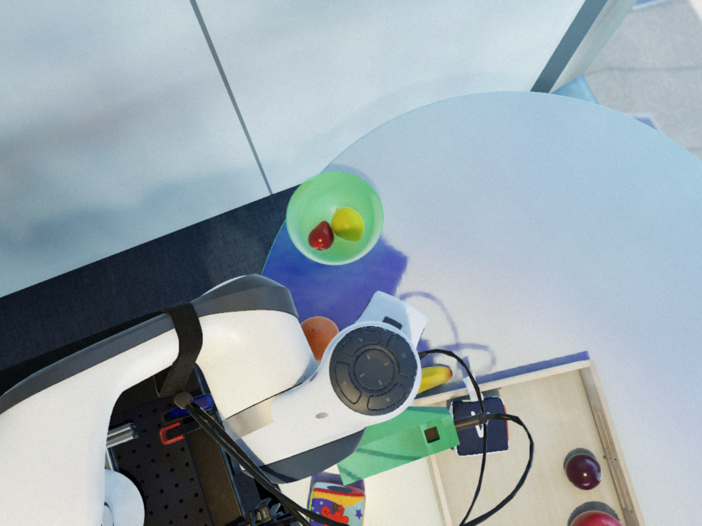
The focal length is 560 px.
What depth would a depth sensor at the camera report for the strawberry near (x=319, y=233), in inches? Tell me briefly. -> Close to 35.5 inches.
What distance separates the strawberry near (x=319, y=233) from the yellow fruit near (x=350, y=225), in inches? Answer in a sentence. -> My estimate is 2.0 inches.
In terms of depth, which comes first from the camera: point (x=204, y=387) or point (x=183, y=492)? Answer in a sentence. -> The closer one is point (x=183, y=492).
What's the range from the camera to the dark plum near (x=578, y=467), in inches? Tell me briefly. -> 32.6 inches or so.
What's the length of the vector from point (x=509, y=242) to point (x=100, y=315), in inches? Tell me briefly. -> Best guess: 61.5 inches.
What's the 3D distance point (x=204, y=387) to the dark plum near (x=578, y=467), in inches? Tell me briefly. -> Around 54.8 inches.
